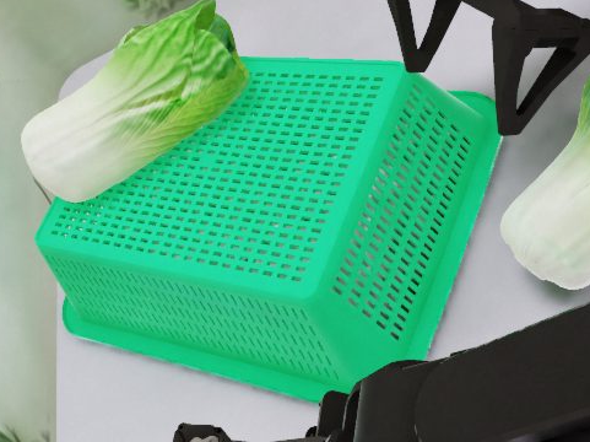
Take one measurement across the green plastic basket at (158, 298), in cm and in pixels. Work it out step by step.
True size ~ 24.8 cm
Edges: (216, 375), (304, 57)
Size in the image = sqrt((304 - 216)**2 + (375 - 57)**2) = 330 px
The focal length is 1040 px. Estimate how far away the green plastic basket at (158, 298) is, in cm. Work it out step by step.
Distance from the camera = focal length * true size / size in the image = 1040 * 24.8 / 330 = 78.2 cm
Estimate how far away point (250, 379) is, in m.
0.761
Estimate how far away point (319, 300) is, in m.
0.661
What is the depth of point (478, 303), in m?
0.707
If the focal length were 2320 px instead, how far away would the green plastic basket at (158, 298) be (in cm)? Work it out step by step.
Distance from the camera = focal length * true size / size in the image = 2320 * 24.8 / 330 = 174.4 cm
